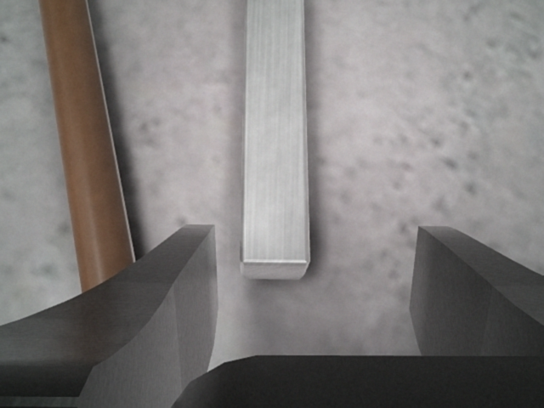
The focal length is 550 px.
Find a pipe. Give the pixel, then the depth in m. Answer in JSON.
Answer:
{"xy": [77, 150], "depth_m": 0.152}

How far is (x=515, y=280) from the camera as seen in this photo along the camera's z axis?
8.1cm

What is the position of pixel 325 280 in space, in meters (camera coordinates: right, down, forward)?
(0.015, 0.022, 0.157)

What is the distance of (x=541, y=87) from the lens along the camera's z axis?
7.17 inches

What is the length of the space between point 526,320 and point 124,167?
0.13 metres

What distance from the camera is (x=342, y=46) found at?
18.5 cm

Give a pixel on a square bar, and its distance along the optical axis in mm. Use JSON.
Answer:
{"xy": [269, 187], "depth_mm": 146}

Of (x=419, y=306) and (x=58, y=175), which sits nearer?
(x=419, y=306)

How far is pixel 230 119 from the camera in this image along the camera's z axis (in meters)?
0.17

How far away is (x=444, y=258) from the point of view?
3.84 inches

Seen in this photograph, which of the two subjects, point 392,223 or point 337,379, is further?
point 392,223

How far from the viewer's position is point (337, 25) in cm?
18.7

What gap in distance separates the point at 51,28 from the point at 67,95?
0.03 metres

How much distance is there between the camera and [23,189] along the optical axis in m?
0.16

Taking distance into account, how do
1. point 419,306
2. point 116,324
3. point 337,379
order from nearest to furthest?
point 337,379
point 116,324
point 419,306

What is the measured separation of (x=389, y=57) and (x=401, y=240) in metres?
0.06

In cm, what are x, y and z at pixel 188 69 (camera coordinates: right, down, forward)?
(-2.7, -4.4, 17.9)

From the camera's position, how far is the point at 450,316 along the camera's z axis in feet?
0.31

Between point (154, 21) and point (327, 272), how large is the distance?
0.10m
